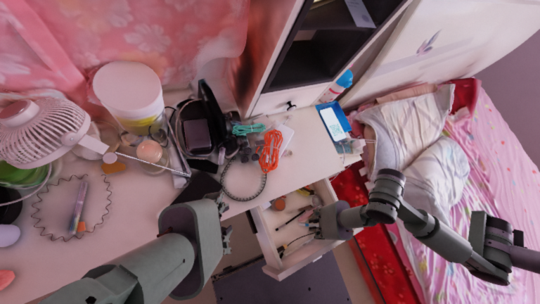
Input: Can you tell how far the open desk drawer at 269,217 is from the camera? Report lengths in m. Return JSON.
Output: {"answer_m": 0.703}
Input: What's the z-distance of the clip fan at 56,133 from the camera? Report lengths in m. Return JSON.
Output: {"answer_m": 0.359}
Input: How far off is the pillow at 387,155 from whoever took this picture? Report lengths in m. Return JSON.
Output: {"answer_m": 0.994}
Input: How far away from the viewer does the white canister at 123,86 sit? Report lengths in m. Return JSON.
Output: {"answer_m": 0.416}
Input: How far is the spot at pixel 264,244 located from the pillow at 387,155? Report lengths in m. Return JSON.
Output: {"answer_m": 0.722}
Input: Tell me the distance between the white canister at 123,86 and the spot at pixel 266,102. Report lengths in m. Return JSON.
Output: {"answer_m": 0.319}
